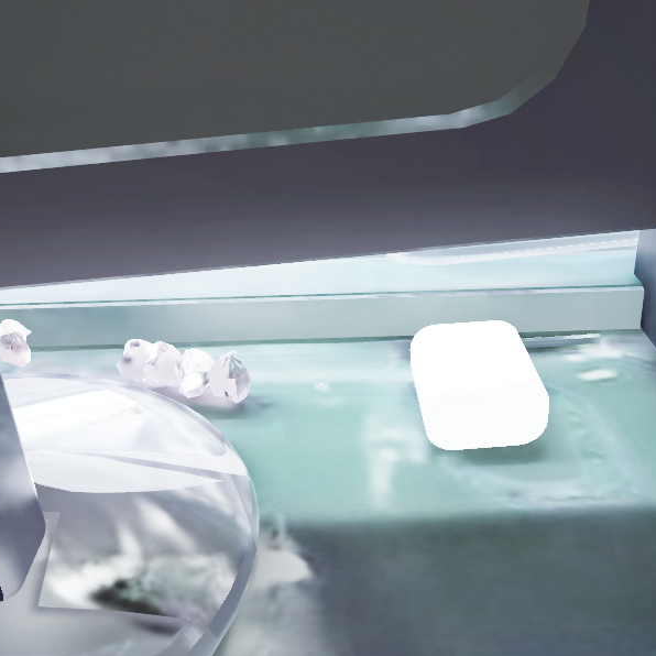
Tell me how wide the white power adapter is. (Unit: cm) A rough figure will do. Digits only.
4
how far is the small white lumps at pixel (152,363) from the white power adapter at pixel (489,373) in real life
(Unit: cm) A rough figure will do. Digits only.
12
